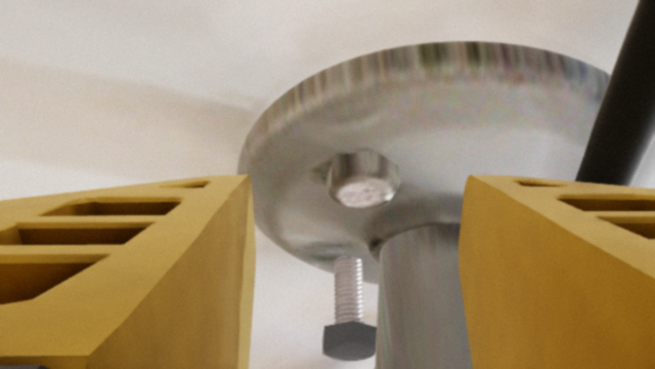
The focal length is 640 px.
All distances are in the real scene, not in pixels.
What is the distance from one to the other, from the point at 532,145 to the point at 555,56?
0.50 inches

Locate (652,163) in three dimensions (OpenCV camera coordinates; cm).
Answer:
(5.1, -0.3, 10.0)

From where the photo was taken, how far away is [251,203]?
8.5cm

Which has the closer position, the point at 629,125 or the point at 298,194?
the point at 629,125

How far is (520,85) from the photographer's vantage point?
0.087 m

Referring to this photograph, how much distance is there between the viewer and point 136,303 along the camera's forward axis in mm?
30

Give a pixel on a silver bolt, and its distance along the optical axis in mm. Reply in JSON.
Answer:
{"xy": [374, 179], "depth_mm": 96}

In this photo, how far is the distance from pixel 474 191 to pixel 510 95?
16 millimetres

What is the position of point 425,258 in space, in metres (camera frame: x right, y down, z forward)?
(0.016, 0.012, 0.103)

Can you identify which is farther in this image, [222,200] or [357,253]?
[357,253]

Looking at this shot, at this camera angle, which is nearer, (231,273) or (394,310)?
(231,273)

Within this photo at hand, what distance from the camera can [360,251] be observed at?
0.127 metres

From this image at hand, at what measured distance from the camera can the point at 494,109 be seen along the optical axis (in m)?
0.088

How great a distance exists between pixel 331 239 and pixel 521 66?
0.052 metres

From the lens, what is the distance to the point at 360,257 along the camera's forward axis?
0.427 ft

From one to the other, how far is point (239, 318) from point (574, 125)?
0.054 meters

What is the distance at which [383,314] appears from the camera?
0.346ft

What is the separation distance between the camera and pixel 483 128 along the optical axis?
0.090 m
